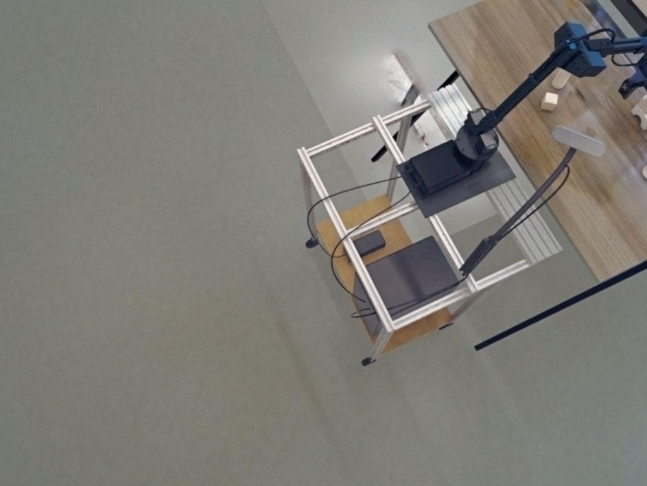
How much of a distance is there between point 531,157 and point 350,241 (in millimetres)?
495

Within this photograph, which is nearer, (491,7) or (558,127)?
(558,127)

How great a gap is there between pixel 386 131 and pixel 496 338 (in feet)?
2.87

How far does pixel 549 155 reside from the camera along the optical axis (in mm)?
1254

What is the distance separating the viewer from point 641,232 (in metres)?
1.18

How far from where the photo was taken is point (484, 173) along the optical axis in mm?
1233

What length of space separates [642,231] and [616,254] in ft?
0.29

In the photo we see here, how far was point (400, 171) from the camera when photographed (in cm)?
124.2

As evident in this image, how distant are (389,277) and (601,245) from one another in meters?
0.53

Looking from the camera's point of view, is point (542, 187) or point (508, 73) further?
point (508, 73)

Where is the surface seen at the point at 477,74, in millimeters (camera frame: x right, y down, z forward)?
(402, -437, 1333)

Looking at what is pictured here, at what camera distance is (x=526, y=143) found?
1266 mm

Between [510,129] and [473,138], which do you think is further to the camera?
[510,129]

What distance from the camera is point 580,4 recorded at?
1.40 meters

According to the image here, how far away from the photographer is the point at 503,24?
1381mm

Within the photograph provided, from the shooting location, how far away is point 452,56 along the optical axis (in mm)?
1355

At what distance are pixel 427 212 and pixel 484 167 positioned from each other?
0.18 meters

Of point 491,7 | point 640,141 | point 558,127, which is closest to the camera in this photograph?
point 558,127

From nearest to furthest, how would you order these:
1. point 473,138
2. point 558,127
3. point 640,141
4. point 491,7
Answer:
point 558,127 < point 473,138 < point 640,141 < point 491,7

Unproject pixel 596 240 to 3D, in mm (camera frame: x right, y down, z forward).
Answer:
(630, -7, 1181)

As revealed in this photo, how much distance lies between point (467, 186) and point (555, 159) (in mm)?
233

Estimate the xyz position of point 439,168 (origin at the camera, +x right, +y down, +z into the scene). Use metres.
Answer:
(0.269, -0.172, 1.187)

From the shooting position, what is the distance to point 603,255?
1170mm
